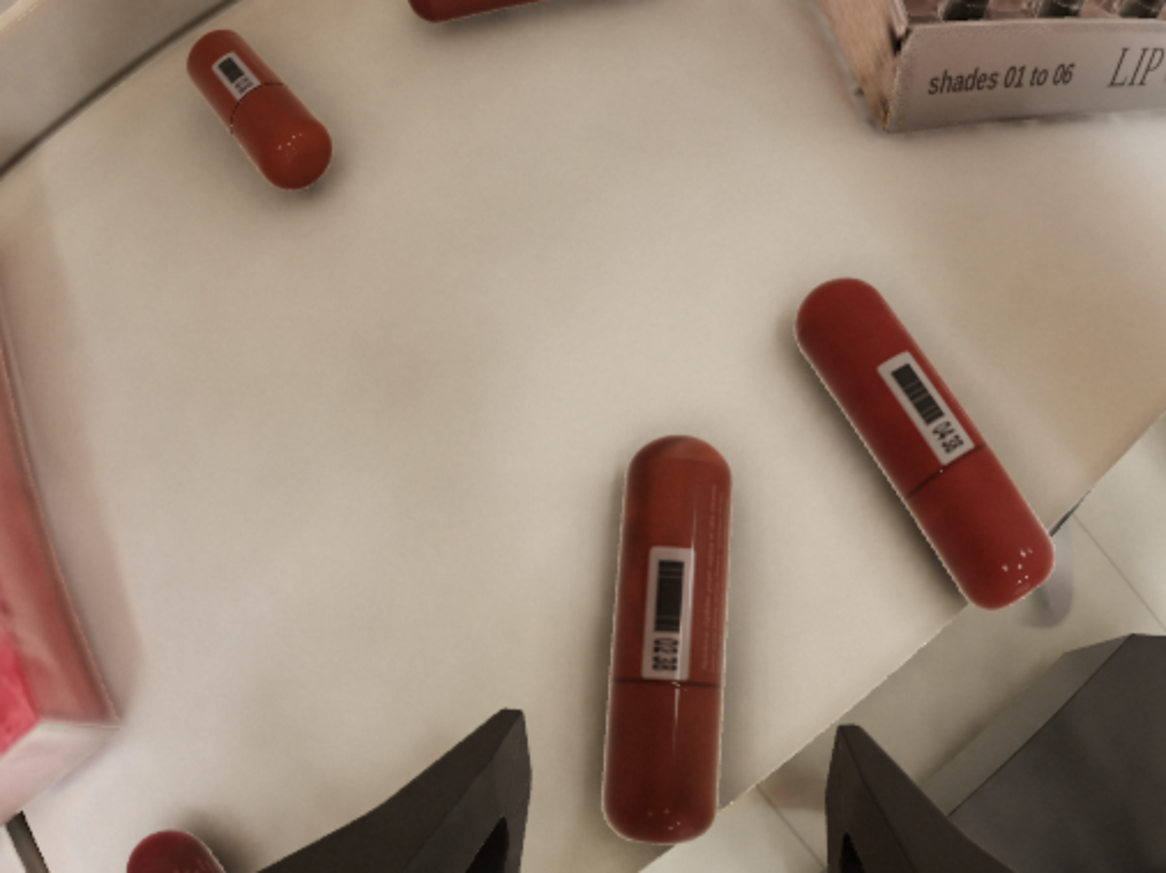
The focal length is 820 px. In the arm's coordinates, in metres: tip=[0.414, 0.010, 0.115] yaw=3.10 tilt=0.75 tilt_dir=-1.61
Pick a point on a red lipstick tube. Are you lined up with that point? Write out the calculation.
Red lipstick tube: at (694, 491)
Spot straight below the gripper: (682, 749)
Gap right in the image ≈ 0.000 m
Gap up in the image ≈ 0.048 m
Image right, in the arm's axes = (cos(yaw), sin(yaw)) = (cos(3.10), sin(3.10)) = (-0.999, 0.042)
Image up, in the arm's axes = (-sin(yaw), cos(yaw)) = (-0.042, -0.999)
Move = gap right × image right + gap up × image up = 0.000 × (-0.999, 0.042) + 0.048 × (-0.042, -0.999) = (-0.002, -0.048) m
Goal = tip + move = (0.414, 0.010) + (-0.002, -0.048) = (0.412, -0.038) m
Length of the move = √((-0.002)² + (-0.048)²) = 0.048 m
Lined up (within 0.02 m)? 0.048 ≥ 0.02, so no
